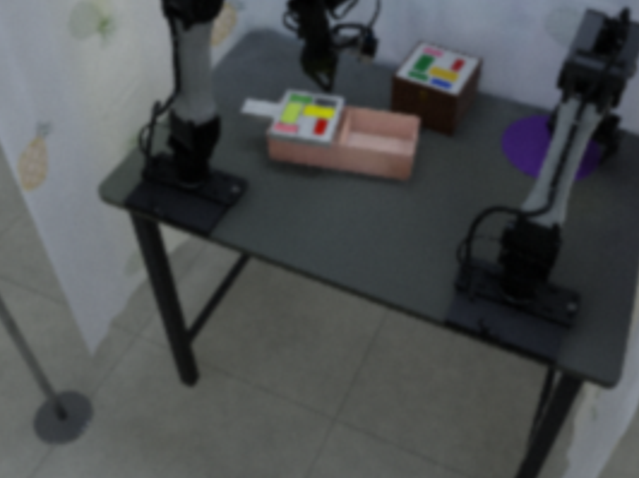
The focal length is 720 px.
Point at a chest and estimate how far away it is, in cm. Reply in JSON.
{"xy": [448, 92], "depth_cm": 140.0}
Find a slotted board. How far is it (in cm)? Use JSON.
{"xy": [306, 133], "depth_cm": 134.2}
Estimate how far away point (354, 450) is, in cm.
176.5
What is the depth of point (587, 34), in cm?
103.0
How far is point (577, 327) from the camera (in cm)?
115.3
